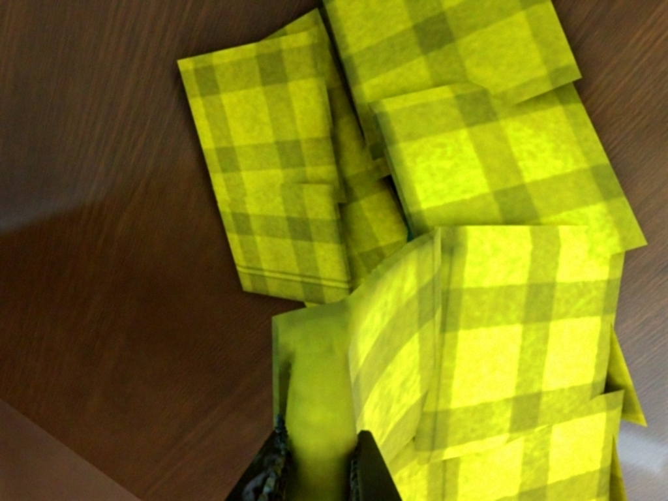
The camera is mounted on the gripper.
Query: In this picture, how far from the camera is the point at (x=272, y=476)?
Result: 6.6 centimetres
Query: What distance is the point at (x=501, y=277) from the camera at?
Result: 15.4 centimetres
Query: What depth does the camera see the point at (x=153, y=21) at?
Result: 25.4 centimetres
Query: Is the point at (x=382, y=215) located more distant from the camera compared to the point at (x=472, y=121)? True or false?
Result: True
